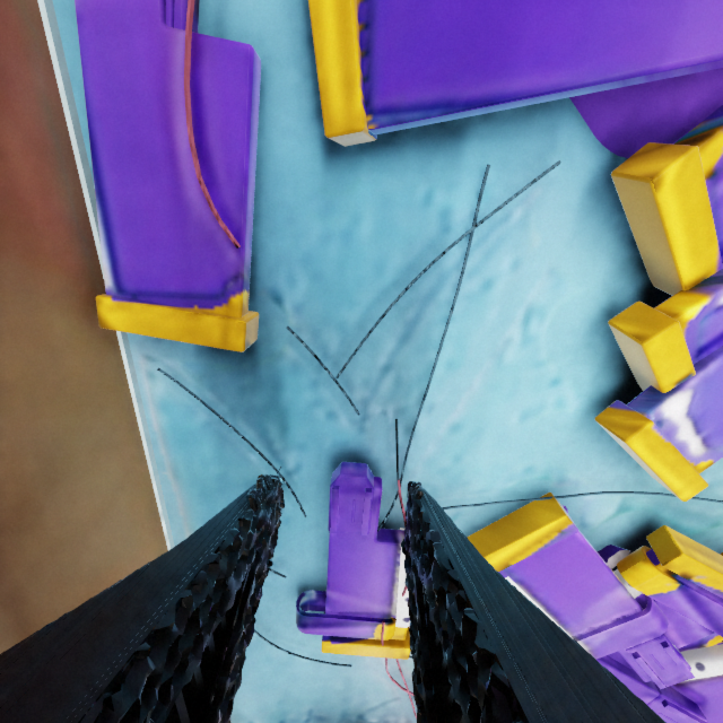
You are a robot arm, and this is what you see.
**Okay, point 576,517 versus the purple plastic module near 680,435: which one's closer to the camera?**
the purple plastic module near 680,435

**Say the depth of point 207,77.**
62 mm

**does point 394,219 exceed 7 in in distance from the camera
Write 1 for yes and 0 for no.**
0

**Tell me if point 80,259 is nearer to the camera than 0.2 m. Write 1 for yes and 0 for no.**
1

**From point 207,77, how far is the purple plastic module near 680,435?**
136 mm

